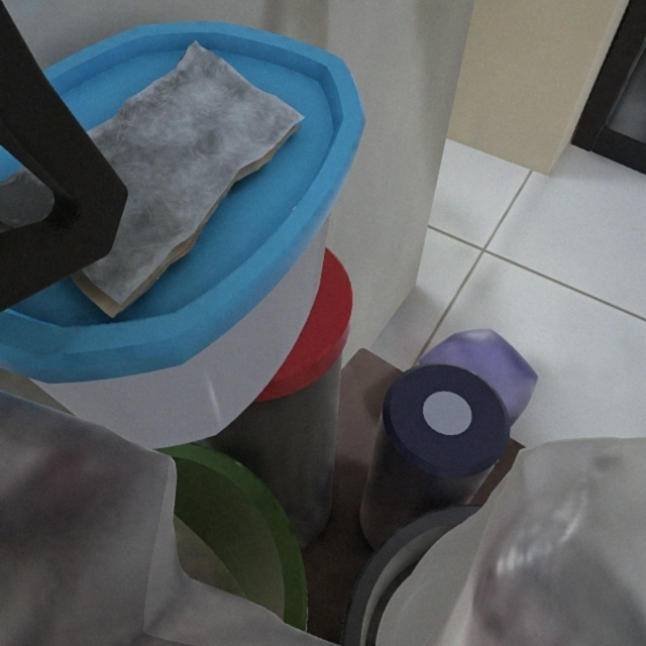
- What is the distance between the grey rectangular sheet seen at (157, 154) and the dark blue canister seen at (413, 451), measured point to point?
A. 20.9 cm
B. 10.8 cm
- A
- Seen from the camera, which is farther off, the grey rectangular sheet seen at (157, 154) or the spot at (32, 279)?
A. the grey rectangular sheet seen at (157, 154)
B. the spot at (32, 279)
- A
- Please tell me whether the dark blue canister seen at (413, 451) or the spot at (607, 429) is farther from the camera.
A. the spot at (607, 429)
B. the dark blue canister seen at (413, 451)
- A
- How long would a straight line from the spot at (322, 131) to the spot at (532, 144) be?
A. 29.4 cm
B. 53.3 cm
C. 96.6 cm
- C
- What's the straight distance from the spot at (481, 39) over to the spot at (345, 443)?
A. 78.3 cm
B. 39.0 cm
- A
